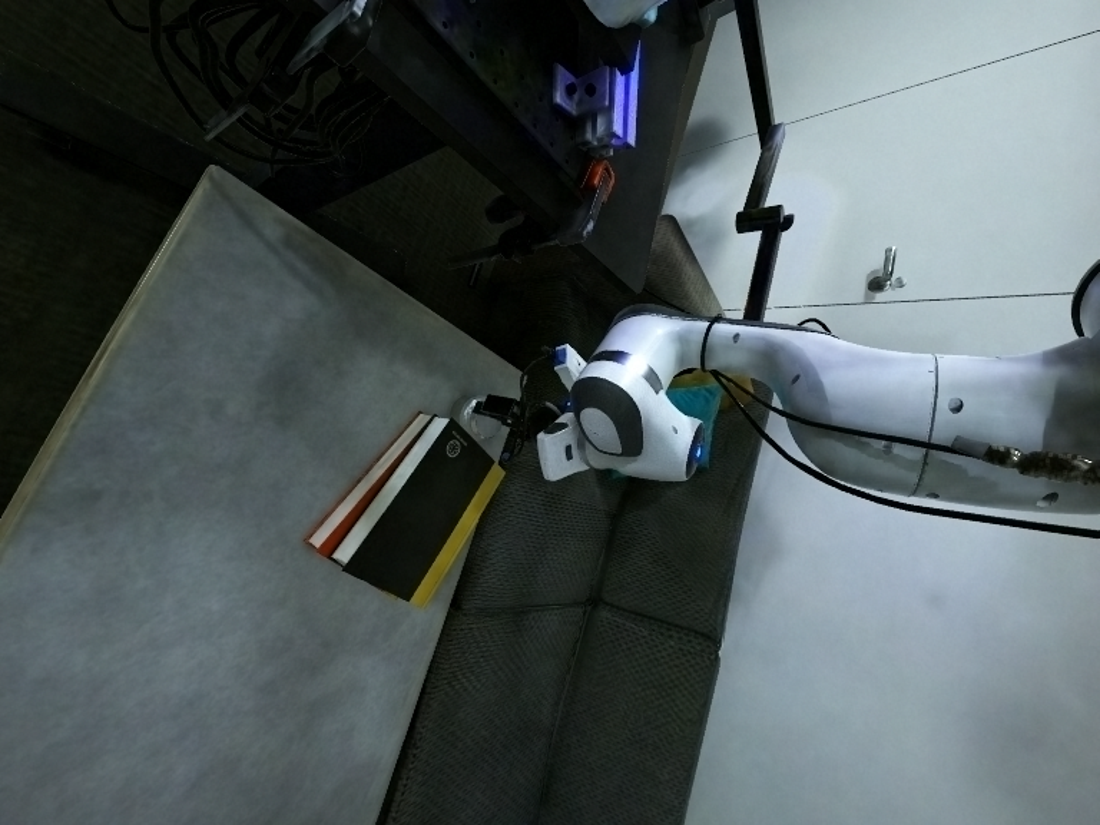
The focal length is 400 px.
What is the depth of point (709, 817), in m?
1.104
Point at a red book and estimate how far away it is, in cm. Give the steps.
Position in the image: (354, 499)
Endpoints: (315, 551), (415, 414)
Size in the image = √((415 − 315)² + (551 − 414)²) = 170 px
Real size ≈ 23.3 cm
Distance = focal length × real size ÷ size in the image = 400 × 23.3 ÷ 170 = 54.8 cm
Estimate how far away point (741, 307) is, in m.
1.563
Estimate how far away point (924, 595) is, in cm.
101.6
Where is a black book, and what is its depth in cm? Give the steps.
Position in the image: (446, 481)
Endpoints: (374, 585), (479, 444)
Size in the image = √((479 − 374)² + (585 − 444)²) = 176 px
Real size ≈ 24.1 cm
Distance = focal length × real size ÷ size in the image = 400 × 24.1 ÷ 176 = 54.8 cm
